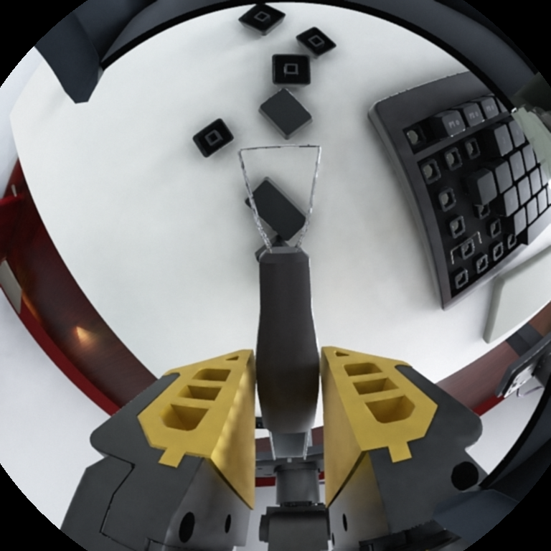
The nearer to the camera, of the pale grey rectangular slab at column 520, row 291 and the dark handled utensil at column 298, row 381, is the dark handled utensil.
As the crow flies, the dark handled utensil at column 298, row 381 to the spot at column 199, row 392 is 0.034 m.
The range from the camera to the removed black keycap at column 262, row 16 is 0.063 m.
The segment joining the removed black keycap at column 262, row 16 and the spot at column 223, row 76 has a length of 0.043 m.
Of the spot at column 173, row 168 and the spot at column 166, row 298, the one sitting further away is the spot at column 166, row 298.
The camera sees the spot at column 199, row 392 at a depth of 0.057 m.
